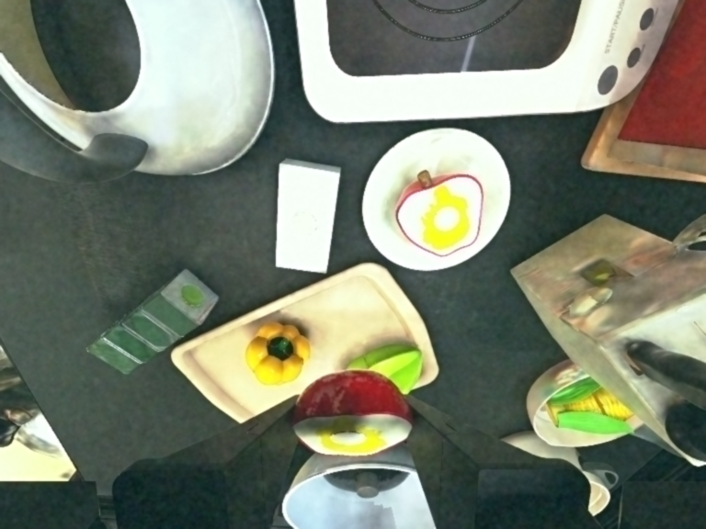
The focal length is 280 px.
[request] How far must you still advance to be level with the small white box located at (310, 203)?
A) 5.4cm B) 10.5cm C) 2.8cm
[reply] A
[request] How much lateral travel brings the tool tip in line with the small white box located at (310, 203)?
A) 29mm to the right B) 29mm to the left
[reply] B
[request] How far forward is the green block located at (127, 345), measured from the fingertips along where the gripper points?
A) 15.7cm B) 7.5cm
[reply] B
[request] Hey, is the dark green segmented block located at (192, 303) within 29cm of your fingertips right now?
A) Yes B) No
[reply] A
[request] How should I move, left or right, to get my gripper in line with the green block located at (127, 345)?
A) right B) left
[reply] B
